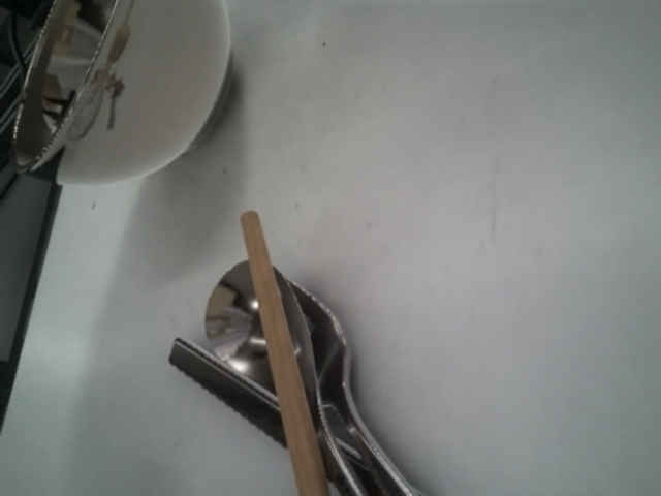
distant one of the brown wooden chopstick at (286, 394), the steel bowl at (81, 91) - the steel bowl
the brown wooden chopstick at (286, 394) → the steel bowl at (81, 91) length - 13.5 centimeters
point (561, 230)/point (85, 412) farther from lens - point (85, 412)
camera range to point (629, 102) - 13.8 centimeters
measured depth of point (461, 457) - 14.4 centimeters
